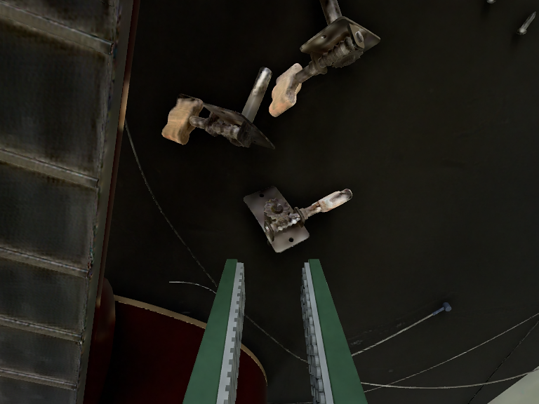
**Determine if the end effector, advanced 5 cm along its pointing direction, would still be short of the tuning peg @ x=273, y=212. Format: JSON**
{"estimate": false}

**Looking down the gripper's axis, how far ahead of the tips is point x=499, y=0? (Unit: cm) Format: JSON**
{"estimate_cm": 4}

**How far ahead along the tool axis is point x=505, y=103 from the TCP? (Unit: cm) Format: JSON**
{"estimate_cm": 4}

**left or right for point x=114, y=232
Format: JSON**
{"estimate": "left"}

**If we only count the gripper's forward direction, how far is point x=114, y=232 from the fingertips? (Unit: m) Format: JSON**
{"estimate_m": 0.04}

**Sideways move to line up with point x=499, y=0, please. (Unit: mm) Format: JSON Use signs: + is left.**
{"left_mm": -95}

